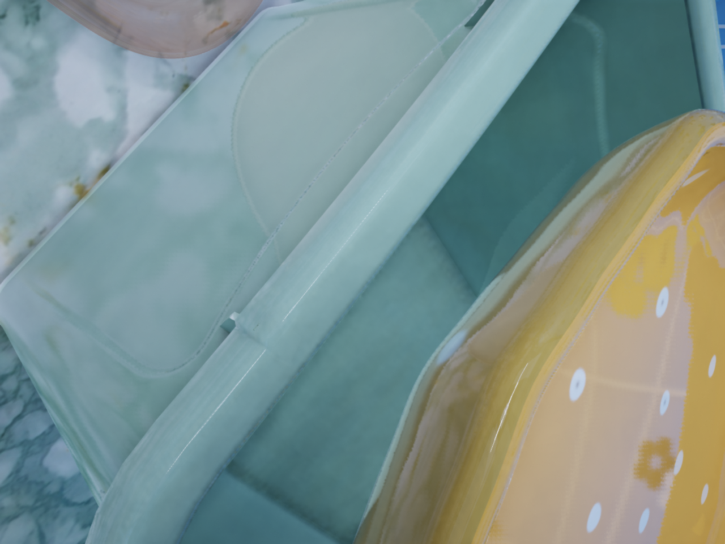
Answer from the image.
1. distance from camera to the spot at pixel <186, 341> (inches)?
About 6.3 in.
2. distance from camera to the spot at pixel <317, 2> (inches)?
About 10.6 in.
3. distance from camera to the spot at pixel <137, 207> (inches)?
About 9.3 in.
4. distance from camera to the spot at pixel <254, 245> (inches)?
About 6.8 in.
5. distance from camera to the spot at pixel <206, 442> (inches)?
About 4.5 in.
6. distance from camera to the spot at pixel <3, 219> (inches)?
About 10.2 in.
